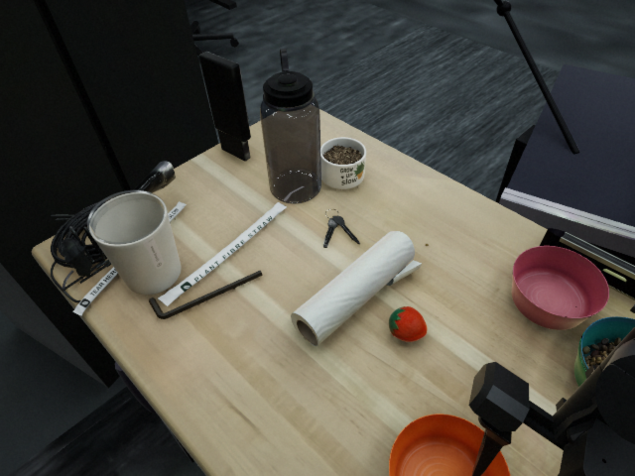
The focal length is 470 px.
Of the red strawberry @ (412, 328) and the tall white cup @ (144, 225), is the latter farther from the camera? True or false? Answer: True.
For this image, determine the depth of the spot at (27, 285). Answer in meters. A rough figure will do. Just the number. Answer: 1.19
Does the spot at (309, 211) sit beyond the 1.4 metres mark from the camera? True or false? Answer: False.
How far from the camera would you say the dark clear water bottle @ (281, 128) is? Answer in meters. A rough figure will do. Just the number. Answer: 0.68
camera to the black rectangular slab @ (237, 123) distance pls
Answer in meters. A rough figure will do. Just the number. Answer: 0.81
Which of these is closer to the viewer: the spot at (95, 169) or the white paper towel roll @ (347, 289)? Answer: white paper towel roll @ (347, 289)
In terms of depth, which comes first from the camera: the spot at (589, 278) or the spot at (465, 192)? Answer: spot at (589, 278)
